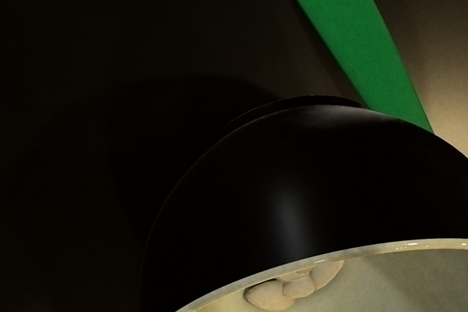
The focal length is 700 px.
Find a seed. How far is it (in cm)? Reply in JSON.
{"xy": [264, 298], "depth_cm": 24.5}
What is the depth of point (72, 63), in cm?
23.3
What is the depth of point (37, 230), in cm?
24.5
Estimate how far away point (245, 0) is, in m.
0.234
